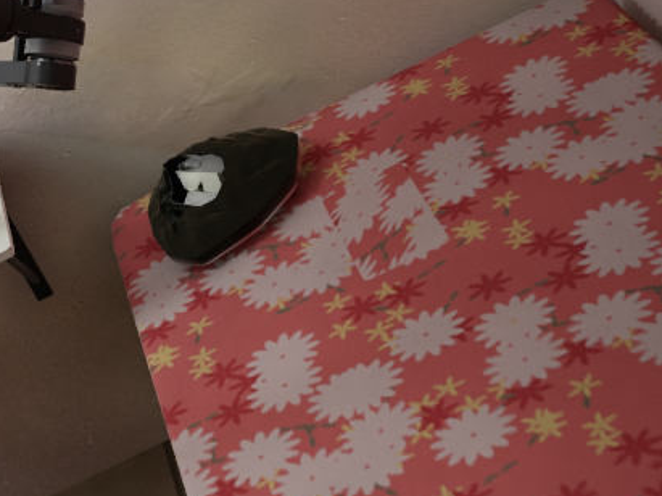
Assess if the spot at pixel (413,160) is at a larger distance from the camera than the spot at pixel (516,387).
yes
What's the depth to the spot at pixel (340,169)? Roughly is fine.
I'd say 314 cm.
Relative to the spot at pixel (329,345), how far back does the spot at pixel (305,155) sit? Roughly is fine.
By about 49 cm.
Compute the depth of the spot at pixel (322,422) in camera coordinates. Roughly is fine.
It's about 259 cm away.
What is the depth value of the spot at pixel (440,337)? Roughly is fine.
Approximately 265 cm.
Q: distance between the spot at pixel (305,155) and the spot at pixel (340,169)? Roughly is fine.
About 11 cm.
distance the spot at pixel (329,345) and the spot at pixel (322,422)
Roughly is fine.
Approximately 18 cm.
